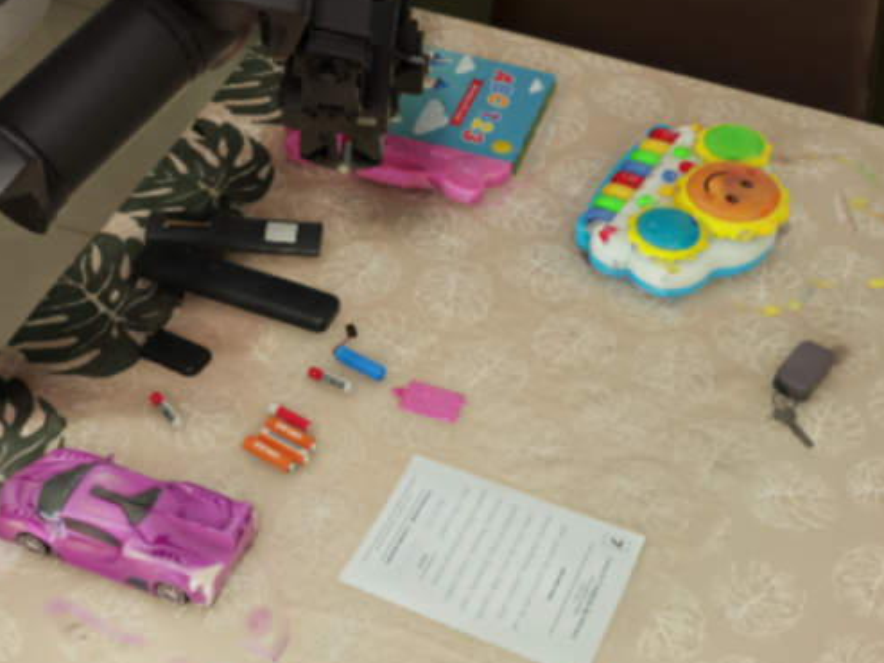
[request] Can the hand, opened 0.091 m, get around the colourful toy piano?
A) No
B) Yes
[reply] A
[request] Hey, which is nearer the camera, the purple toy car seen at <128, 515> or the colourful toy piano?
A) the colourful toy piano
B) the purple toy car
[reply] B
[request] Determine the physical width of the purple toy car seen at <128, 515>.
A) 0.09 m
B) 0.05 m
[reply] A
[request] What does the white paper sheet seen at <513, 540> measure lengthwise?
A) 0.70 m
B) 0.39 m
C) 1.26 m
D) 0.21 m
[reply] D
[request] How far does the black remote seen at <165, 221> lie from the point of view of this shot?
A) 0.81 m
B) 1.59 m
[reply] B
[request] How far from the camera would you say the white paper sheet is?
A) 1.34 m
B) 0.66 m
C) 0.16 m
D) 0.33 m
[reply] A
